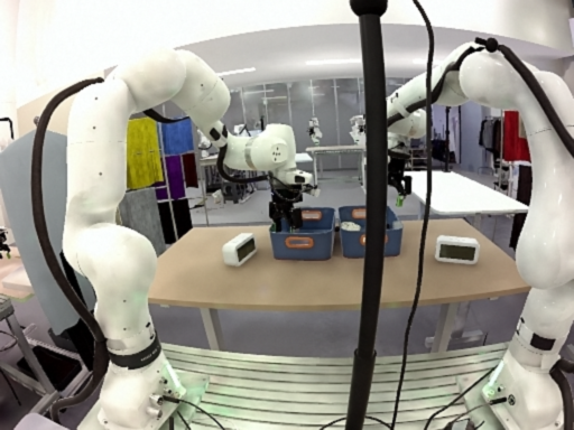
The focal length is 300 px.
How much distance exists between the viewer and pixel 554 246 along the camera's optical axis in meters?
0.29

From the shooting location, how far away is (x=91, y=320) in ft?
1.36

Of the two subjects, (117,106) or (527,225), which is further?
(117,106)

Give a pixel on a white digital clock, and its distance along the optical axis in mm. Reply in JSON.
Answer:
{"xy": [447, 252], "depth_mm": 790}

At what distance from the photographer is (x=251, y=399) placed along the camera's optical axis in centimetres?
56.7

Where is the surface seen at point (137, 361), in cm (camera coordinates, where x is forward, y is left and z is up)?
(47.0, 28.3, -27.7)

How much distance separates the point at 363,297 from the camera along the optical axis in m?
0.26

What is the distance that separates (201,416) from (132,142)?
208.8cm

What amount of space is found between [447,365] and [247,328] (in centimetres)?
158.8

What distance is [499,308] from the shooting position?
5.772 ft

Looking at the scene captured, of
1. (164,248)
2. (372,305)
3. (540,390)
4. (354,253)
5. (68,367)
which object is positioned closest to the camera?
(372,305)

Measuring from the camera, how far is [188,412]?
506 millimetres

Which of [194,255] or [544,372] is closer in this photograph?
[544,372]

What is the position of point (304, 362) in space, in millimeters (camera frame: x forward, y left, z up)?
(671, -43, -362)

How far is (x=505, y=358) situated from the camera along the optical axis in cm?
43.1

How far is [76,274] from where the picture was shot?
1155 mm

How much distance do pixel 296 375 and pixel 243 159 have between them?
1.851 feet

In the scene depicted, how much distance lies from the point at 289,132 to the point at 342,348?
1.40m
